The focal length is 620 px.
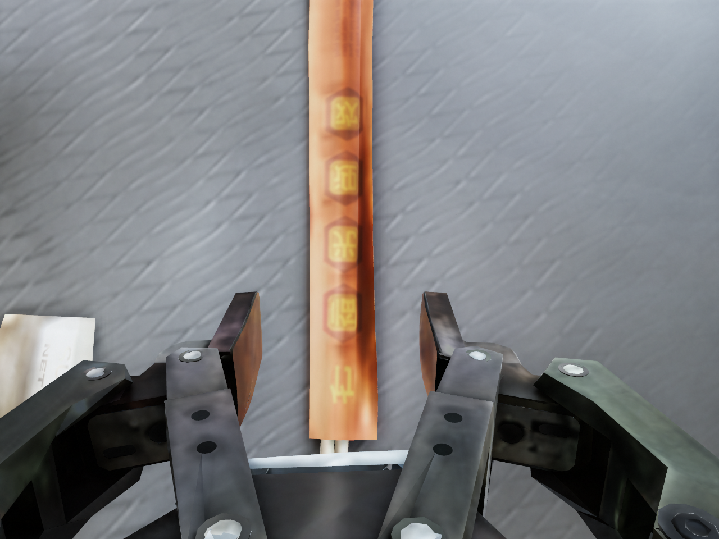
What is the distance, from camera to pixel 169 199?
0.799 ft

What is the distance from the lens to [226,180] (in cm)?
24.5

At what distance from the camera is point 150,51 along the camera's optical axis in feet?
0.832

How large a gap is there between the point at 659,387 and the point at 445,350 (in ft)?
0.443

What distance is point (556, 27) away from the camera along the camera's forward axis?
0.258 metres

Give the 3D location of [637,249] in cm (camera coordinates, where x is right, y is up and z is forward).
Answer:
(11.0, 0.8, 24.4)

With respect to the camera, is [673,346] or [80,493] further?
[673,346]

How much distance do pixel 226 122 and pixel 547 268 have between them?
0.140 meters

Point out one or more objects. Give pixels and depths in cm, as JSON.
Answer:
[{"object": "red chopstick packet", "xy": [349, 391], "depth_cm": 22.7}]

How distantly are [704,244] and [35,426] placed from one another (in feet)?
0.784

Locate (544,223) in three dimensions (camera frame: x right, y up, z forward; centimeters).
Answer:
(7.3, 1.8, 24.5)

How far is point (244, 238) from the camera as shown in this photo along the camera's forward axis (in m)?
0.242

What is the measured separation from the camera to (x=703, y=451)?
103 mm

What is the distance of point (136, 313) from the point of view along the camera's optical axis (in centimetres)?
23.6

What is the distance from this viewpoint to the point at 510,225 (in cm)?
24.5

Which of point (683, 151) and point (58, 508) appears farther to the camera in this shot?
point (683, 151)

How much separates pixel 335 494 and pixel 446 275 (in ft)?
0.496

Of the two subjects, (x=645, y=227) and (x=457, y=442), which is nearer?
(x=457, y=442)
